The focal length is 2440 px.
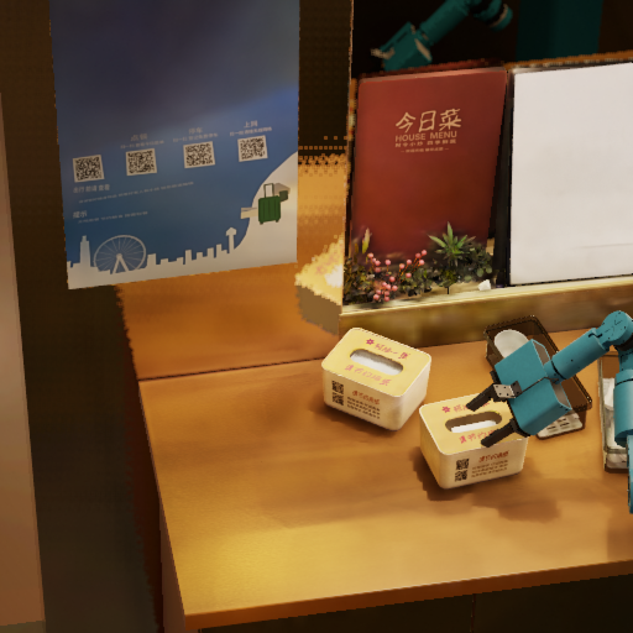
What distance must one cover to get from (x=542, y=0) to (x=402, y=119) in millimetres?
327

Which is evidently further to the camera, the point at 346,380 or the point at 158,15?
the point at 346,380

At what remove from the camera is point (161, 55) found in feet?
13.250

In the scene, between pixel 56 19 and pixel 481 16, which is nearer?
pixel 56 19

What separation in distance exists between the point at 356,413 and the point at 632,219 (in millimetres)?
639

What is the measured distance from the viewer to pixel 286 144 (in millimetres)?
4208

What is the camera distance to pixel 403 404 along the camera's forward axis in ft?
14.291

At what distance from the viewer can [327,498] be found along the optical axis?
4269 mm

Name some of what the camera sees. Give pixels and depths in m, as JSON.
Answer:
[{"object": "yellow tissue box", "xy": [341, 396], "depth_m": 4.403}, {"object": "artificial green plants", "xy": [453, 249], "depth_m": 4.494}]

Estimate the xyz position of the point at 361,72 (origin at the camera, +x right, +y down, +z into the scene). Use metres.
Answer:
(0.080, -0.431, 4.315)

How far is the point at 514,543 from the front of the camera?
13.761 feet

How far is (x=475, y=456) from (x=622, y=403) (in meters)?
0.322

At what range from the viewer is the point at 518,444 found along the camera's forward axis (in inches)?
167.67

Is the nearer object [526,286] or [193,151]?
[193,151]

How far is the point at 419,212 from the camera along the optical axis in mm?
4514

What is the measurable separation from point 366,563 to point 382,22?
93.7 centimetres

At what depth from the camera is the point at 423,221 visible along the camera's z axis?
4.530 meters

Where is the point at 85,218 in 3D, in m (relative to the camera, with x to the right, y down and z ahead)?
(-0.399, -0.170, 4.228)
